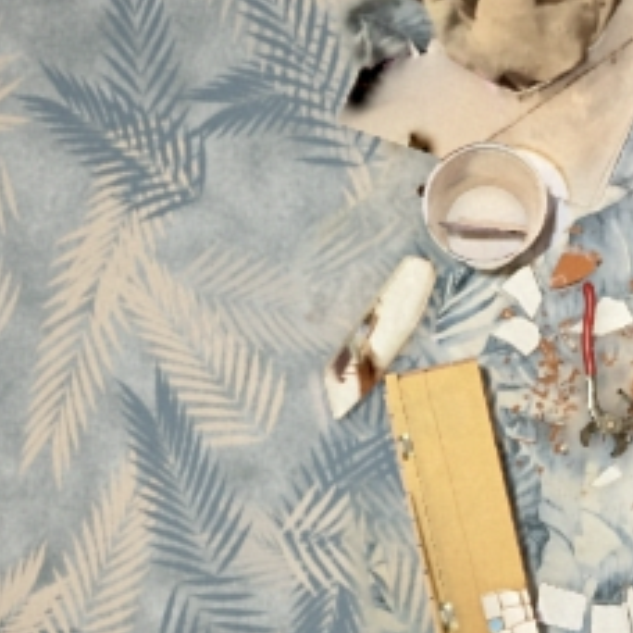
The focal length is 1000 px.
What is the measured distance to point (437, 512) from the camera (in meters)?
0.923

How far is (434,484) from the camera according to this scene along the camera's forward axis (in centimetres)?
92.7

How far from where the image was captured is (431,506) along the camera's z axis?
36.42 inches

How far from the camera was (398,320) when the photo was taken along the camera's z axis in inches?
40.00

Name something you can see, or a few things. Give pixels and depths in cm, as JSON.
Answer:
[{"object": "wooden box", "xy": [467, 628], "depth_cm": 90.4}, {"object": "red handled tile nippers", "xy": [609, 423], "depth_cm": 98.3}]

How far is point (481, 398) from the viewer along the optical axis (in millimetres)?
929

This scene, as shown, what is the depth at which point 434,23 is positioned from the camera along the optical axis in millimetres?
1086

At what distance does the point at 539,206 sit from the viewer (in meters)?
0.948

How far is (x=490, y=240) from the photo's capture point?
1034 millimetres
